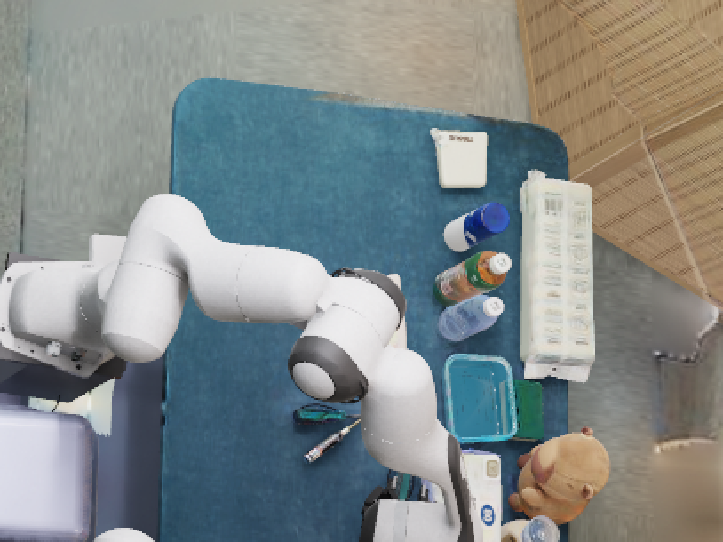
measured distance the clear water bottle at (466,317) to the white packet at (457,159): 1.0 feet
extra depth of the point at (306,155) over the point at (315,281): 2.2 feet
depth to the white packet at (457,159): 15.4 feet
range the large white paper roll pack at (549,295) to the tea bottle at (448,294): 0.6 feet
the clear water bottle at (466,317) observed depth: 14.9 feet
viewer distance to the point at (592,73): 17.4 feet
depth of the tea bottle at (448,294): 15.1 feet
line length the point at (592,73) to the point at (246,281): 5.1 feet
